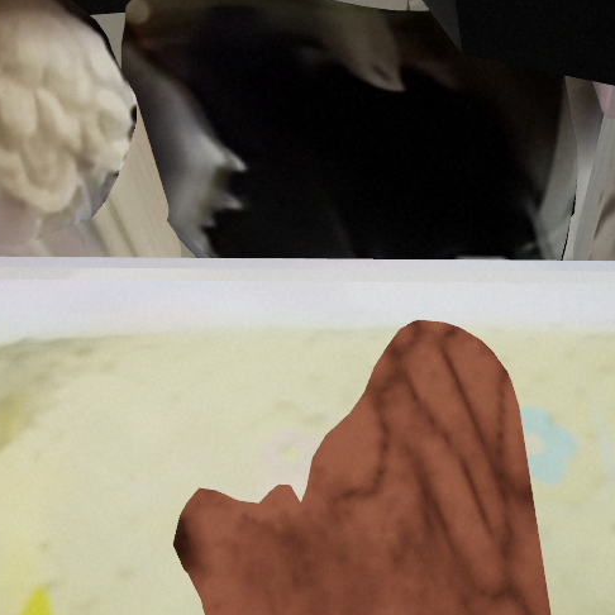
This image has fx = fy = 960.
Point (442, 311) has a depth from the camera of 0.240 metres.
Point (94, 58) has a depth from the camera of 0.511 metres.
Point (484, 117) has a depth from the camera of 0.678 metres.
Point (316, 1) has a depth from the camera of 0.646 metres.
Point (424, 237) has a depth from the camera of 0.656 metres.
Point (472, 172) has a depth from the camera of 0.675 metres.
